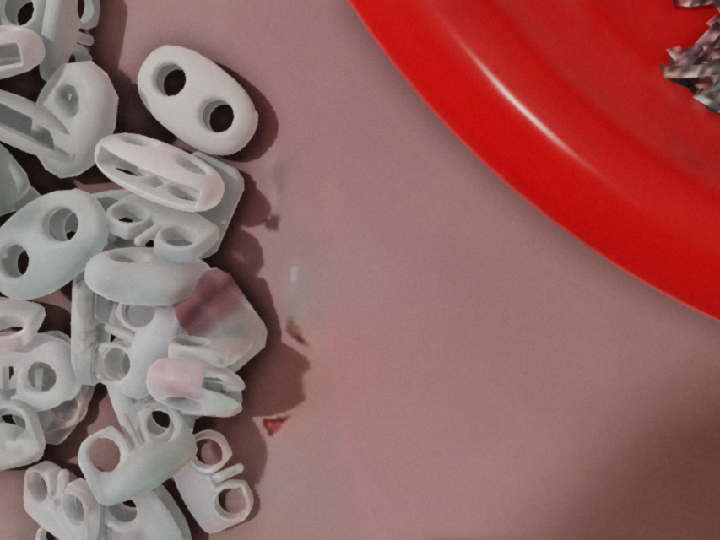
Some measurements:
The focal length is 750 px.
### Identify the one closer to the camera: point (572, 83) or point (568, 321).
Point (572, 83).

### Looking at this photo, what's the depth of point (415, 447), in metres?
0.136 m.

### how far away is point (50, 286) from the camera in this shot
Measure in metres.
0.122 m.

### What's the distance from my viewpoint to point (549, 443), in metres?
0.136 m.

### Along the viewing direction, how far away is point (370, 289), in metres?
0.134 m.

